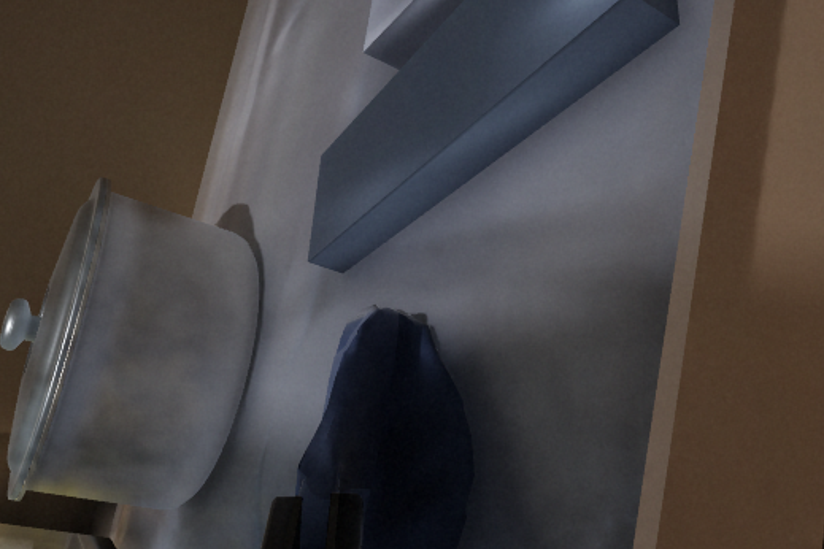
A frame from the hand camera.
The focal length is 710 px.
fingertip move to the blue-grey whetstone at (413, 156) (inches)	1.0 right / 3.5 up / 2.9 forward
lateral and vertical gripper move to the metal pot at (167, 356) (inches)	3.2 left / 0.0 up
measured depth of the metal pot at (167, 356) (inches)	13.0
